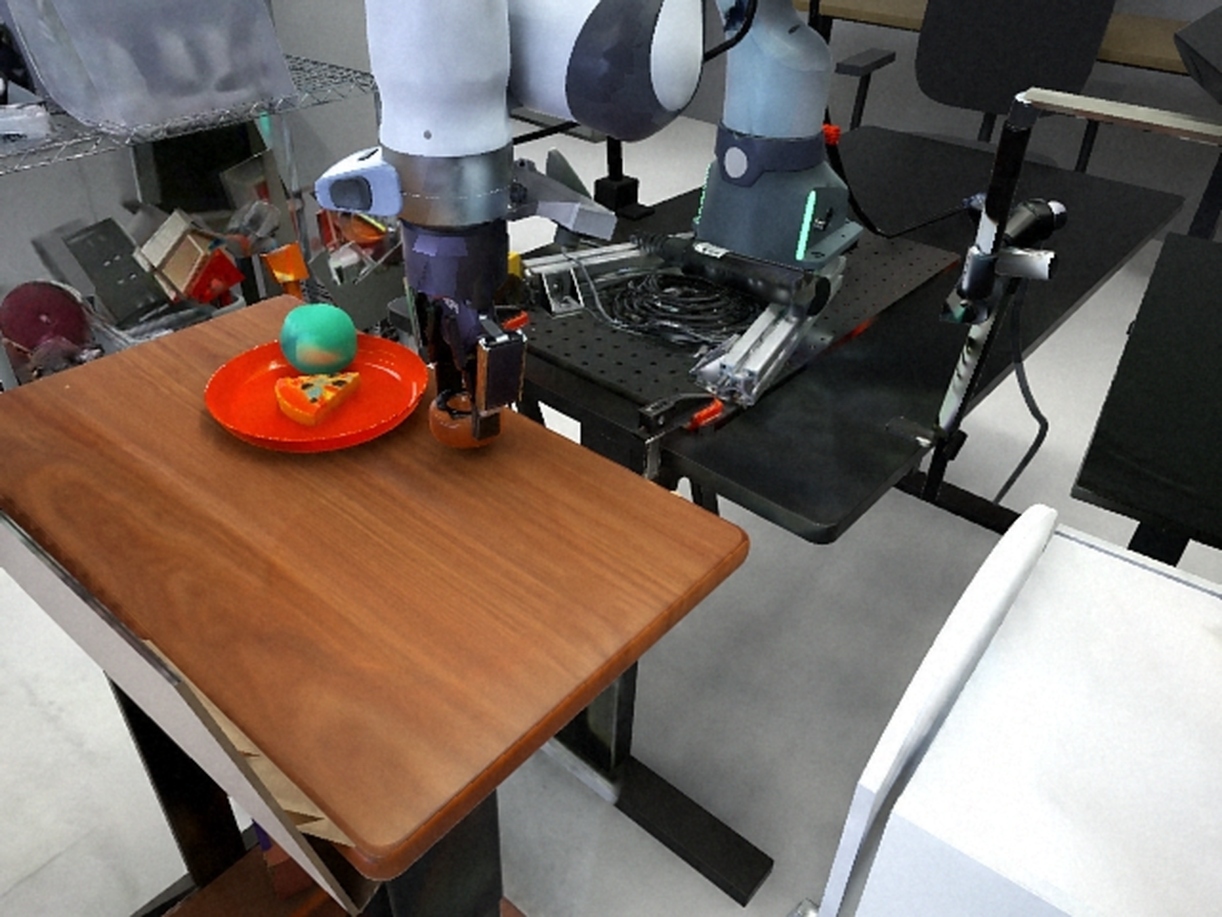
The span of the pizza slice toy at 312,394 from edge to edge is 5.5 centimetres.
